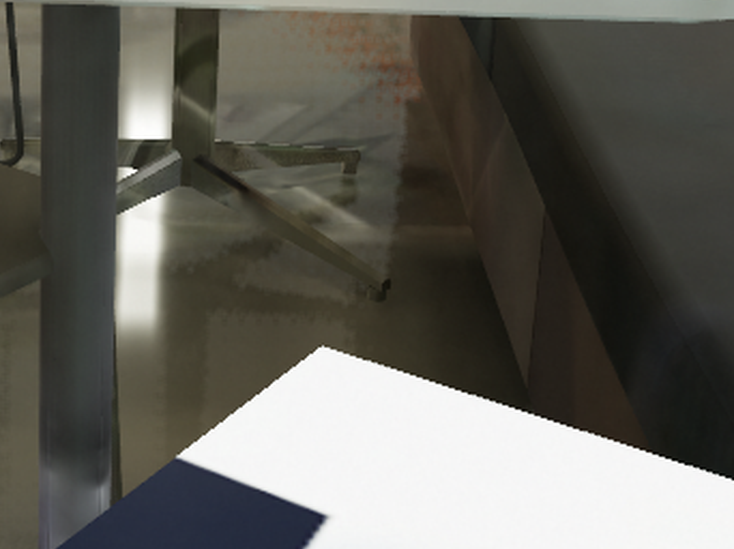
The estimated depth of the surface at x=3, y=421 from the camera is 7.5 feet.
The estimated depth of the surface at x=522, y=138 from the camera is 6.8 feet.
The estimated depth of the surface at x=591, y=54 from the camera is 6.7 feet.
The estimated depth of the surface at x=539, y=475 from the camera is 2.4 feet.
